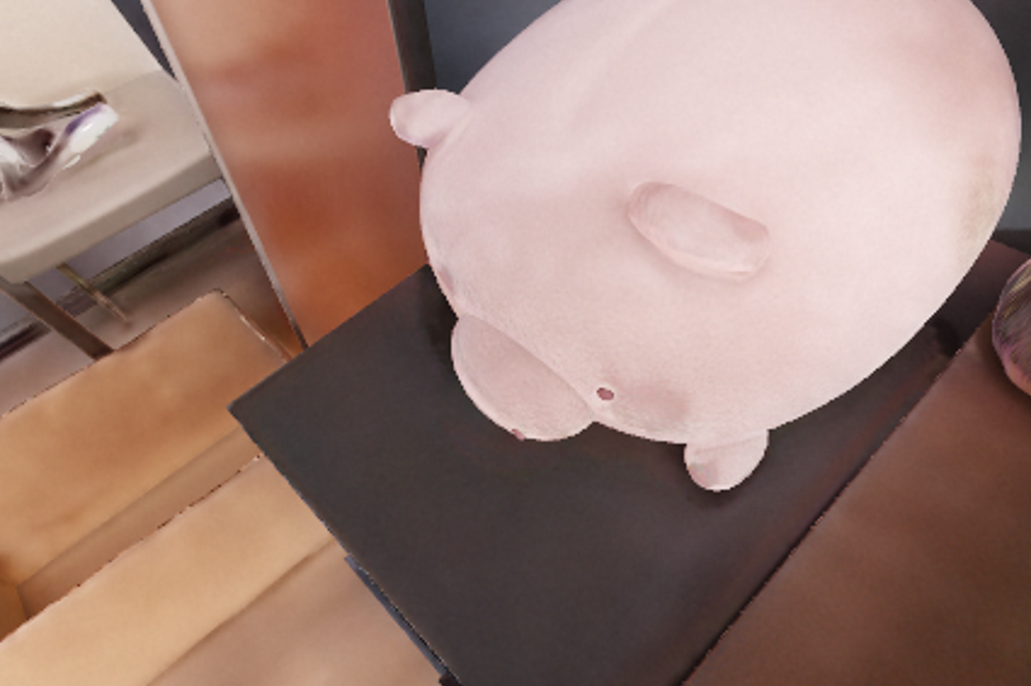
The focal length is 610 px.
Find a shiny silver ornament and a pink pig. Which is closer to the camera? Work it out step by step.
Shiny silver ornament: at (81, 132), depth ≈ 88.7 cm
Pink pig: at (651, 161), depth ≈ 22.1 cm
Depths: 22.1 < 88.7
Closer: pink pig
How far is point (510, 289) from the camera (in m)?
0.24
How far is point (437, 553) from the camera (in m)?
0.32
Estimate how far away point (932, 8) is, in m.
0.25
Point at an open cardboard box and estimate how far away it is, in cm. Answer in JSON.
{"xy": [57, 551], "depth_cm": 112.3}
